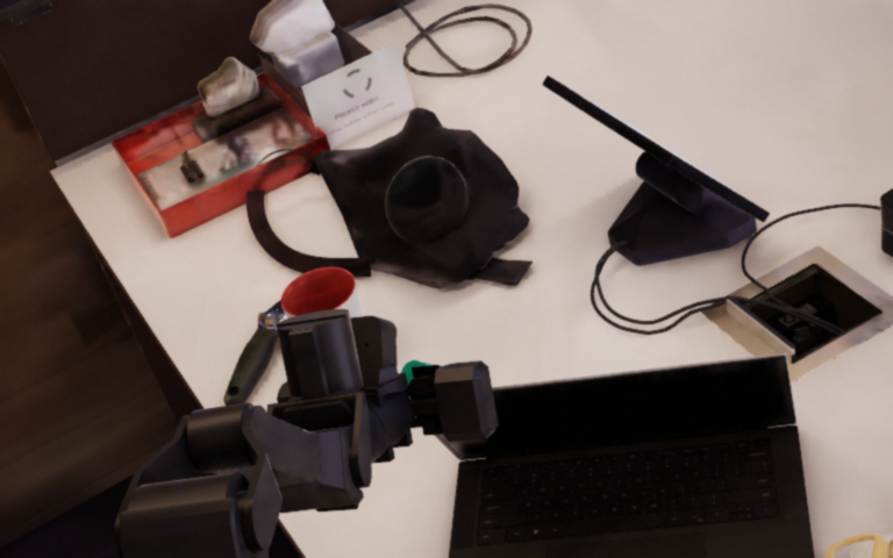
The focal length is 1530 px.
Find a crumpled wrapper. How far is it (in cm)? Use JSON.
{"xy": [245, 86], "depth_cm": 221.8}
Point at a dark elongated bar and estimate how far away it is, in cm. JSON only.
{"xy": [208, 130], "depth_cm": 220.6}
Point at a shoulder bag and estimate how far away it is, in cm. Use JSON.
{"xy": [409, 187], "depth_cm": 183.6}
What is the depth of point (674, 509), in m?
1.454
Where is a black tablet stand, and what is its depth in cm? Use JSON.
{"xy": [665, 210], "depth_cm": 177.5}
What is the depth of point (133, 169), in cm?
222.7
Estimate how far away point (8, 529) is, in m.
2.786
